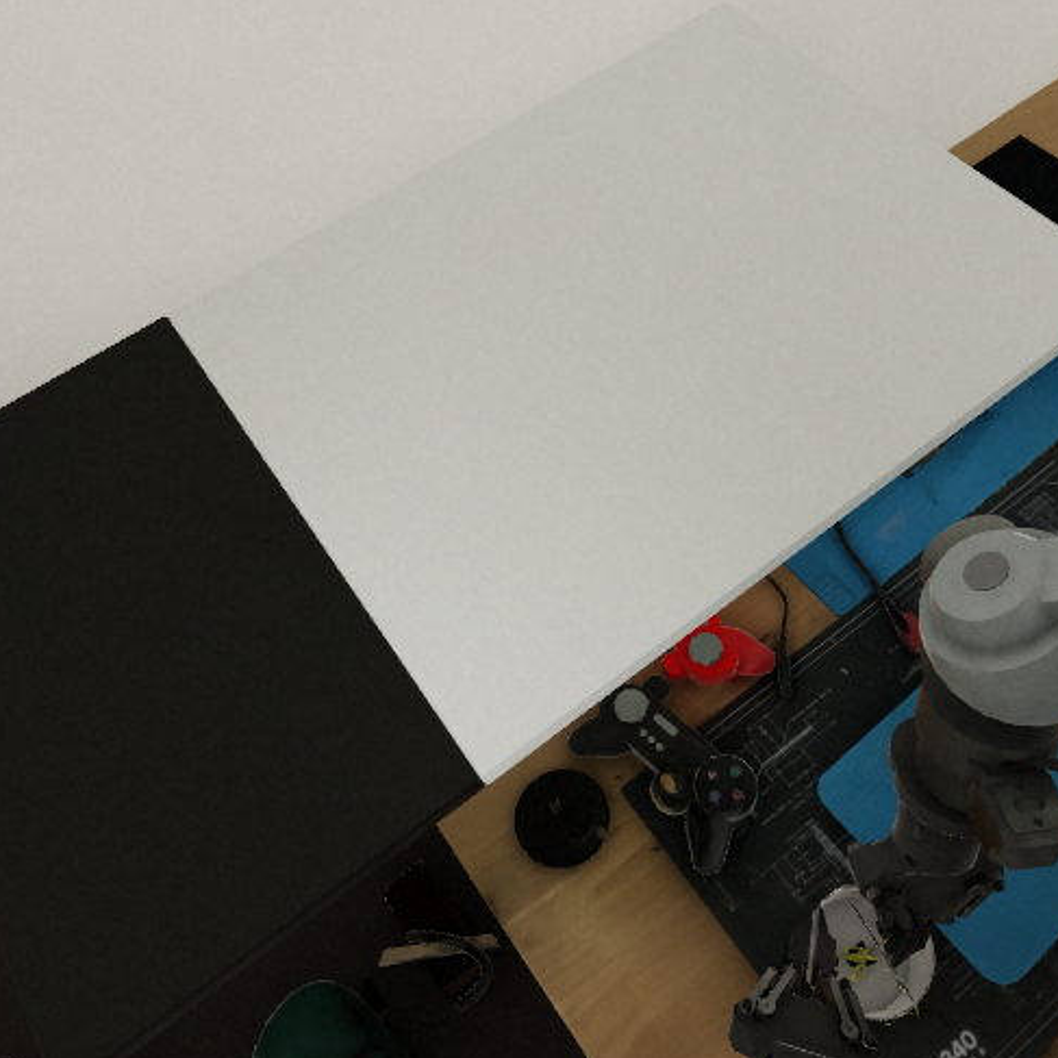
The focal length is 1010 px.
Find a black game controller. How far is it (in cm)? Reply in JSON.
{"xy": [676, 759], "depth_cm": 82.7}
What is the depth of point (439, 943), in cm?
82.9
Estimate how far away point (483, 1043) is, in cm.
85.0
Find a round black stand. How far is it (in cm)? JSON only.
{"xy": [555, 830], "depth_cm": 83.8}
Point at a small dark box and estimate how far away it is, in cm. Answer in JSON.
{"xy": [448, 950], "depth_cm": 82.9}
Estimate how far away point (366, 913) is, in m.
0.913
